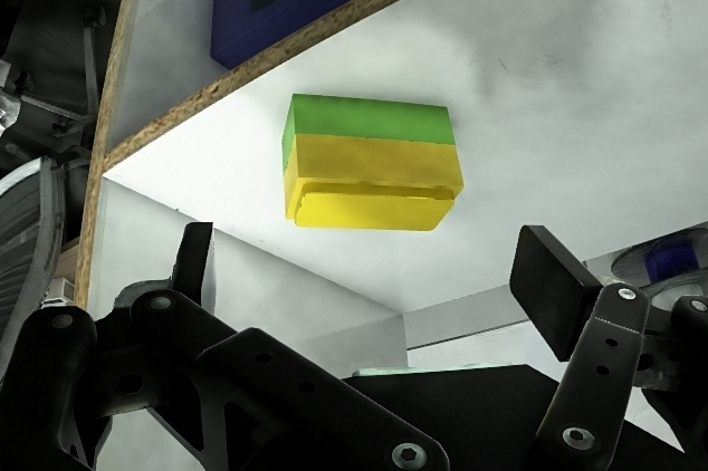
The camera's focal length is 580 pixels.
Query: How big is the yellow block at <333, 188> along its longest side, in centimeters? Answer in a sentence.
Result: Judging from the image, the yellow block at <333, 188> is about 6.9 centimeters long.
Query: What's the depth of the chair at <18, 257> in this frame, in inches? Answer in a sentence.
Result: Relative to the camera, the chair at <18, 257> sits at a depth of 48.1 inches.
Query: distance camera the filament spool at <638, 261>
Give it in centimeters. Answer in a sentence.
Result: From the viewpoint of this photo, the filament spool at <638, 261> is 86.7 centimeters away.
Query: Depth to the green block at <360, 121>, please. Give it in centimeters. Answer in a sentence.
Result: The estimated depth of the green block at <360, 121> from the camera is 21.6 centimeters.
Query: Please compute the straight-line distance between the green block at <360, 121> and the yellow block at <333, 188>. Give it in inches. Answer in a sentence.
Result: The segment joining the green block at <360, 121> and the yellow block at <333, 188> has a length of 1.2 inches.
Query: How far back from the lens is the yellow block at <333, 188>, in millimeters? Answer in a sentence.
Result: From the lens, the yellow block at <333, 188> is about 204 millimeters away.
